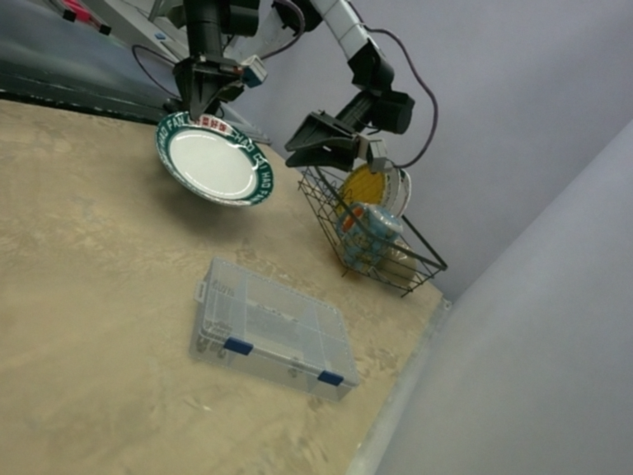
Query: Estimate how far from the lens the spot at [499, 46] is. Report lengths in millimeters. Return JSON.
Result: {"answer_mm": 965}
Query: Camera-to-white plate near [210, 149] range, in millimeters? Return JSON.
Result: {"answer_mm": 652}
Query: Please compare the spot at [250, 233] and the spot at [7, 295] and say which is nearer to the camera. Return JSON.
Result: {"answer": "spot at [7, 295]"}
